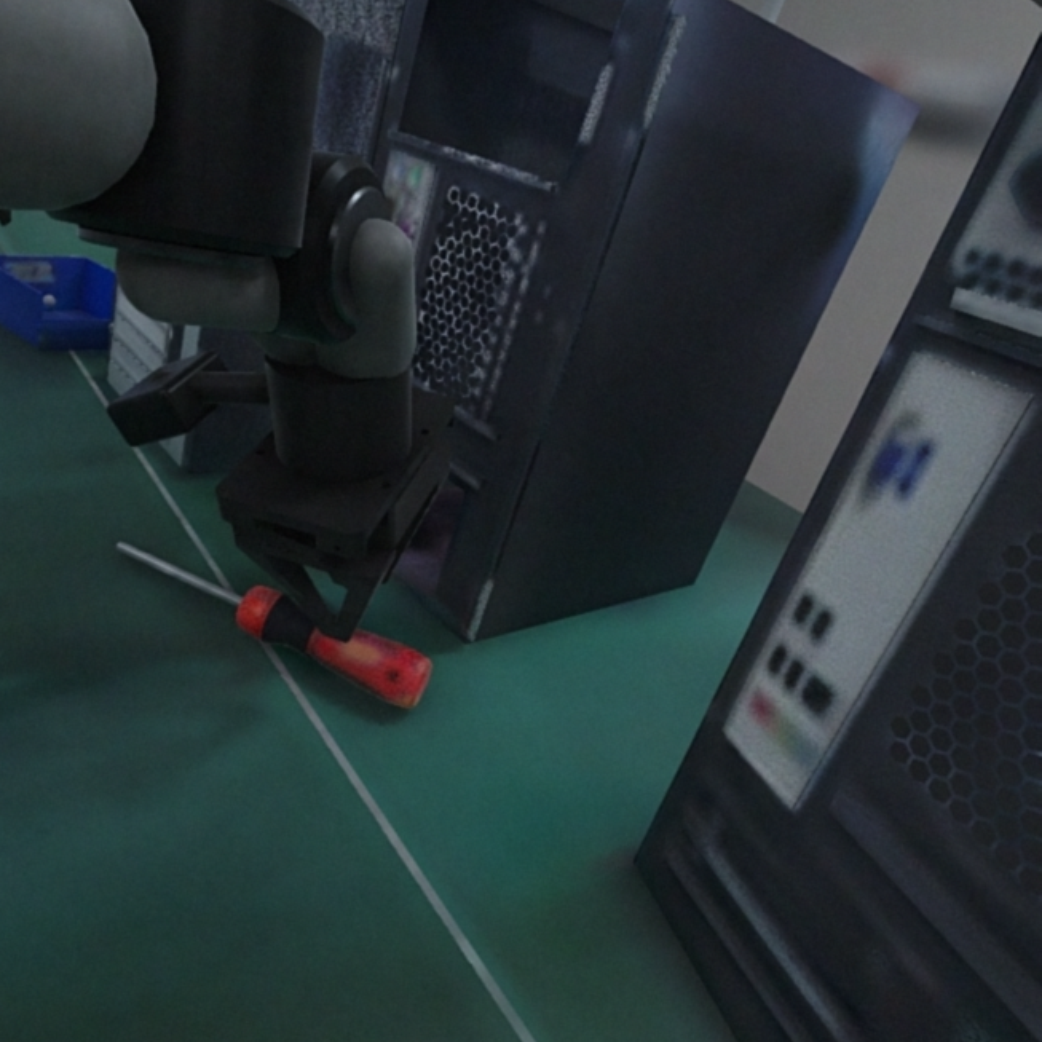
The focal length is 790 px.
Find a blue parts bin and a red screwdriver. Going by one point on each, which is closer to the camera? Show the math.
Blue parts bin: pixel (50, 297), depth ≈ 76.9 cm
Red screwdriver: pixel (273, 613), depth ≈ 41.2 cm
Compare the depths: 41.2 < 76.9
Answer: red screwdriver
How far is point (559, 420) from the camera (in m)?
0.423
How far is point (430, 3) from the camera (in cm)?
46.2
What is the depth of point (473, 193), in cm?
43.1
